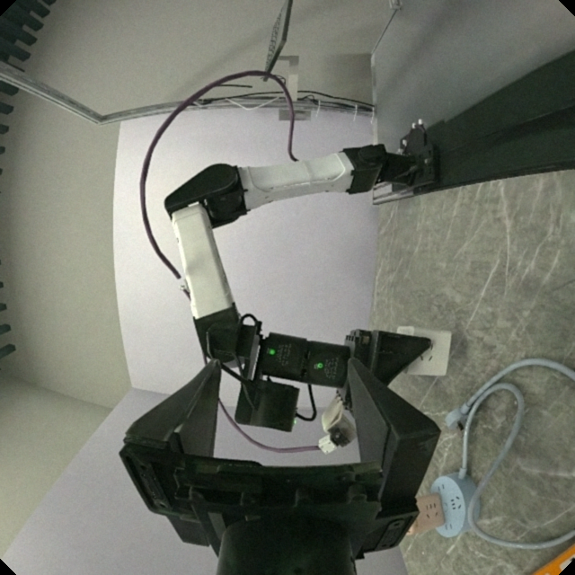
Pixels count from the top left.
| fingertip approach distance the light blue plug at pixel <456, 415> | 9.1 centimeters |
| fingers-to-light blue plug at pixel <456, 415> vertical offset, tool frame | down by 13.4 centimeters |
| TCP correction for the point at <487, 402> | right by 26.1 centimeters / down by 10.4 centimeters |
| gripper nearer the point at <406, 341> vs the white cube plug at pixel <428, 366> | the point at <406, 341> |
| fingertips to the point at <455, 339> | 32.2 centimeters |
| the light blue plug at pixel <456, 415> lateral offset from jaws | right by 23.0 centimeters |
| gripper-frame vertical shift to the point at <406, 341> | down by 3.0 centimeters |
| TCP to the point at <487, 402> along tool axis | 7.2 centimeters |
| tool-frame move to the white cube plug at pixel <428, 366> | right by 17.7 centimeters / down by 6.2 centimeters / forward by 11.6 centimeters |
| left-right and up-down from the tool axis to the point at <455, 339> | right by 26.2 centimeters / down by 5.7 centimeters |
